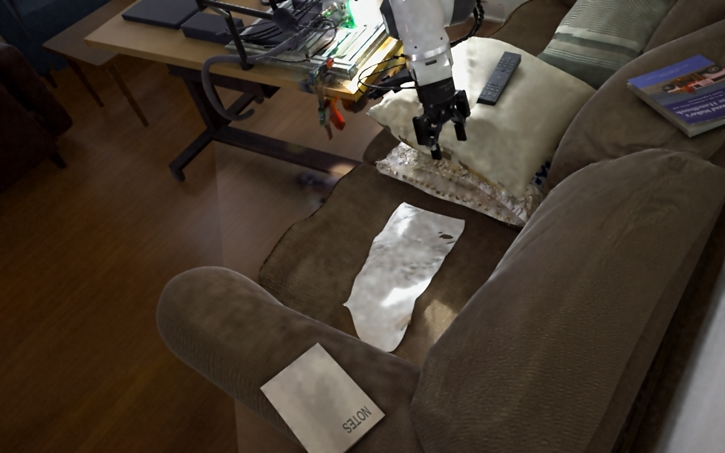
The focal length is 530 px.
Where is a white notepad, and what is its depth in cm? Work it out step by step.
Position in the image: (306, 402)
Edges: (291, 430), (350, 377)
Span in the image = √((350 − 291)² + (430 − 377)²) = 79 px
Physical span ≈ 12.6 cm
Depth = focal length × physical span / span in the image = 530 × 12.6 / 79 = 84.5 cm
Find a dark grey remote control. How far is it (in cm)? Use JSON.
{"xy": [505, 62], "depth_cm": 129.9}
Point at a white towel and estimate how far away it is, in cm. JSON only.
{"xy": [397, 272], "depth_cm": 131.9}
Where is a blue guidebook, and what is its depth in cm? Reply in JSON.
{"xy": [681, 88], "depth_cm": 104.4}
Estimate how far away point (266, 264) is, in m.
1.41
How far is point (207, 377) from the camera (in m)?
1.05
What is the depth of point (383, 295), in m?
1.29
